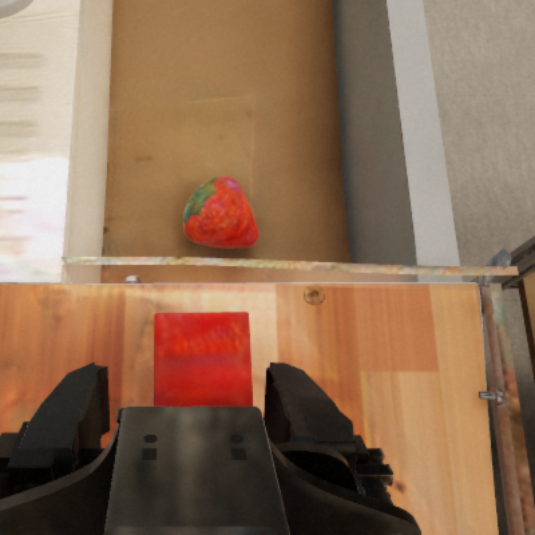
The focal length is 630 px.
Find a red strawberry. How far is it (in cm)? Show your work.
Location: (236, 226)
Edge pixels: (220, 176), (220, 247)
Apparent size = 247 - 176 = 71 px
Physical size ≈ 3.9 cm
Distance from the camera = focal length · physical size / apparent size = 630 · 3.9 / 71 = 34.6 cm
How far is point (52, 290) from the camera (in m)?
0.257
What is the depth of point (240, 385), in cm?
18.3
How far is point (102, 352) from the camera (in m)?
0.248
